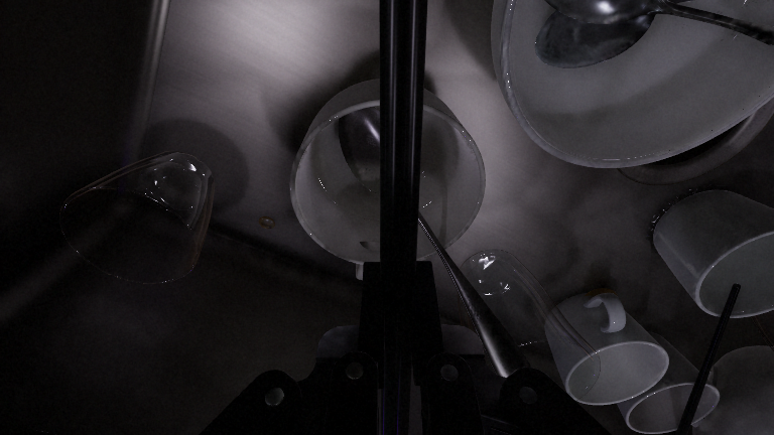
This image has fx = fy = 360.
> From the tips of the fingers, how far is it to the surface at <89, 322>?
21.3cm
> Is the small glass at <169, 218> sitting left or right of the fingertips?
Left
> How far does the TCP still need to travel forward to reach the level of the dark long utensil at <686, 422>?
6.8cm
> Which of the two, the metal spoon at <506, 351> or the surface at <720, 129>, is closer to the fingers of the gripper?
The metal spoon at <506, 351>
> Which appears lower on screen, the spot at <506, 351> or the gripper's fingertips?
The spot at <506, 351>
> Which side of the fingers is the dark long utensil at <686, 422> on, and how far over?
29.3cm right
